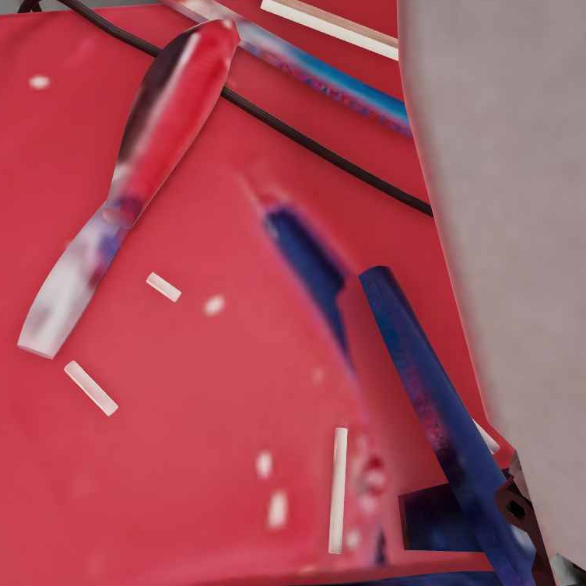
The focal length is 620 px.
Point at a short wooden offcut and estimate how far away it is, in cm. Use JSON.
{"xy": [341, 450], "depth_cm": 22.0}
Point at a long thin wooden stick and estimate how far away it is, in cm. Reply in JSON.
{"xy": [356, 40], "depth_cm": 29.2}
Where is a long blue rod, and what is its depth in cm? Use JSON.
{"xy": [381, 110], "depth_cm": 27.5}
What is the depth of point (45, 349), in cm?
21.0
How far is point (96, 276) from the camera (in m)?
0.22
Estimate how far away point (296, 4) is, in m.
0.29
